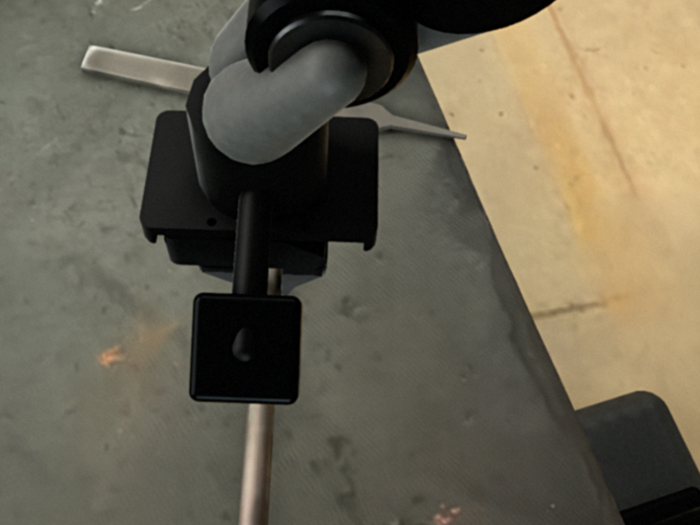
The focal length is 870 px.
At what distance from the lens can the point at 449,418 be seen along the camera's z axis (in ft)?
1.62

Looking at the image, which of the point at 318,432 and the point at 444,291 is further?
the point at 444,291

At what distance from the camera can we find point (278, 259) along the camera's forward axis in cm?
39.0

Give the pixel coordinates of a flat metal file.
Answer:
(97,63)

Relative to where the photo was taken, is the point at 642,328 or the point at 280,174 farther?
the point at 642,328

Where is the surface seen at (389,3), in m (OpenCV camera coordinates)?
(0.012, -0.081, 0.275)

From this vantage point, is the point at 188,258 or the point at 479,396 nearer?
the point at 188,258

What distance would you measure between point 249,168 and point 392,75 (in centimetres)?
7.2

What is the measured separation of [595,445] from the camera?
1247mm

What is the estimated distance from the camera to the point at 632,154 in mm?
1707

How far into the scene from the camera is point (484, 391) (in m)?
0.50

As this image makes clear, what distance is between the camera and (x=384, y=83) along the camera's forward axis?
0.975ft

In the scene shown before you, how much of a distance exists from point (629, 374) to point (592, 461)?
107.8 cm

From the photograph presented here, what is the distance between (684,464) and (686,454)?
0.02 m

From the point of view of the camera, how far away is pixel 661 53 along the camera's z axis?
1.82 meters

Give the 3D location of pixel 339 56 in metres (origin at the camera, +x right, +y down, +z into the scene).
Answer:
(-0.003, -0.065, 0.277)

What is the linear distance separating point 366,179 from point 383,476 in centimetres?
17.9

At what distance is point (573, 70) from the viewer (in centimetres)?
178.1
